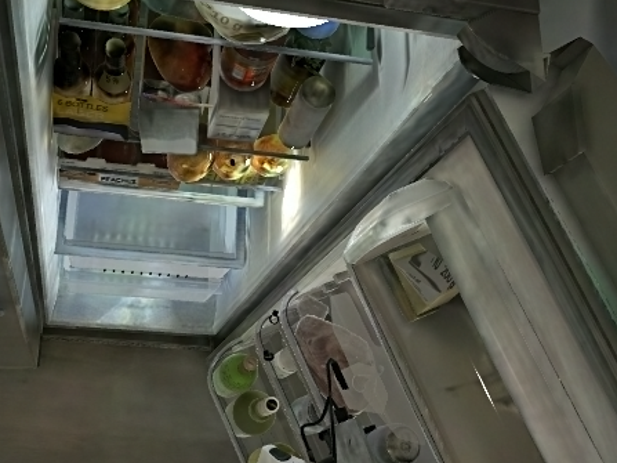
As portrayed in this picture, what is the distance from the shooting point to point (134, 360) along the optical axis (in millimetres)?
2316

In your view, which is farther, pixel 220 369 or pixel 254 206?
pixel 254 206

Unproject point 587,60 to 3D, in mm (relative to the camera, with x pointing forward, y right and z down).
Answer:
(761, 251, -155)

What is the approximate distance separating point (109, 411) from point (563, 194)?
1757 millimetres

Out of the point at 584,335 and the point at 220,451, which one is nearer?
the point at 584,335

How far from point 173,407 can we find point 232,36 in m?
1.519

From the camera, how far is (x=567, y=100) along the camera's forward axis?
2.403 ft

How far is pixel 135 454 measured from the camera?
224.3 cm

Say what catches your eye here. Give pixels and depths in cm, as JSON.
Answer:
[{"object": "slim can", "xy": [289, 131], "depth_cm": 134.3}, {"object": "olive-green bottle", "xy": [251, 412], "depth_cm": 153.1}]

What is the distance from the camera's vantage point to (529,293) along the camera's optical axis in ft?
2.680

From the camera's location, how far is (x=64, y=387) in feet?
7.351

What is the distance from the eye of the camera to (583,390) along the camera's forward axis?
796 mm

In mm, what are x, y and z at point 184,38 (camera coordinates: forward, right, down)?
(1038, -157, -244)

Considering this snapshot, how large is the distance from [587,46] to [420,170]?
8.56 inches

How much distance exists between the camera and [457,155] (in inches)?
33.06

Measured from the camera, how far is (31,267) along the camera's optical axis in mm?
1572

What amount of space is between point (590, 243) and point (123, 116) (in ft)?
2.396

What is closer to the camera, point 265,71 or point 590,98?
point 590,98
